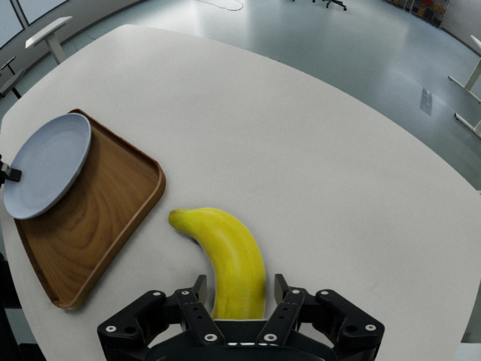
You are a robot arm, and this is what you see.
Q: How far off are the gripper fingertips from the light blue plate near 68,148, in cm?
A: 32.3 cm
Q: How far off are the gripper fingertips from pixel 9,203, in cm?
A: 36.1 cm
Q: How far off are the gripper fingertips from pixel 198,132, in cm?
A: 19.7 cm
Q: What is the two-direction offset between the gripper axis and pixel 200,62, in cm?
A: 7.8 cm left, then 33.0 cm up
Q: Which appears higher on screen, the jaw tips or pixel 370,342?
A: the jaw tips
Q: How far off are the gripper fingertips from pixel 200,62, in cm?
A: 38.8 cm
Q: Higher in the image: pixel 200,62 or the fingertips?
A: pixel 200,62
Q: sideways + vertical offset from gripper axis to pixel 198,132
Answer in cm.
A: 5.7 cm left, then 16.0 cm up
